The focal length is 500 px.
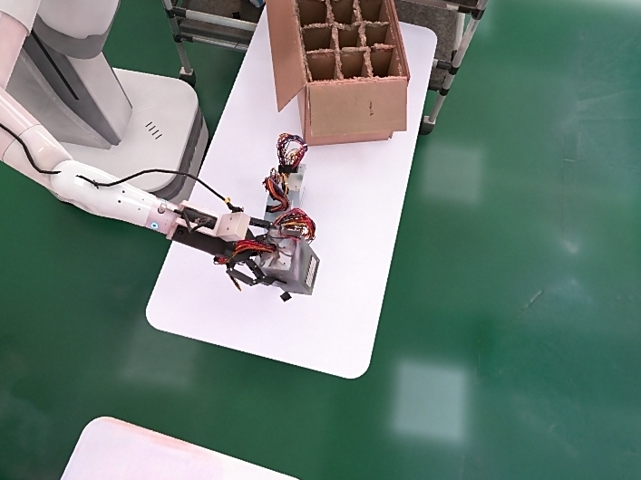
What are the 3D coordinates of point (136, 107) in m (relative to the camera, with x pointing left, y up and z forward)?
(0.683, 0.494, 1.854)

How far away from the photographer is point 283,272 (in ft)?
3.121

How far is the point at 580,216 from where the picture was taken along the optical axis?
2070mm

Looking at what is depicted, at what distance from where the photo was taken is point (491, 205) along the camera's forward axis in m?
2.074

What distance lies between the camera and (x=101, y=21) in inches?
48.93

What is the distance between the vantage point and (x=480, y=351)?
184.9 cm

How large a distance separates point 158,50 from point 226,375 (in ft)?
4.953

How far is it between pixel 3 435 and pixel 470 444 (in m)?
1.594

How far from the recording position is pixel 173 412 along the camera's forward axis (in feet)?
5.690

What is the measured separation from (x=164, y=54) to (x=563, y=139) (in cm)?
185.3

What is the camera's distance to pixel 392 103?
49.77 inches

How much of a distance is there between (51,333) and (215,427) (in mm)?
693

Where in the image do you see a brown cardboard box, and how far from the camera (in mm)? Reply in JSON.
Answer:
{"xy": [315, 35], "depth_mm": 1349}

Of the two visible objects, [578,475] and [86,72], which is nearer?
[86,72]

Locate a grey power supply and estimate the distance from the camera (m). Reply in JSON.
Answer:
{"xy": [291, 253], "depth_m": 0.948}

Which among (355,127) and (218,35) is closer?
(355,127)

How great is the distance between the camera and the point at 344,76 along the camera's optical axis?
1.385 metres

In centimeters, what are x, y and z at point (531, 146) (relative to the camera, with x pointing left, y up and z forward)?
(-94.1, 41.8, 218.7)

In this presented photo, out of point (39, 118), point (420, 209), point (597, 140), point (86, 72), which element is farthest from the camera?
point (597, 140)
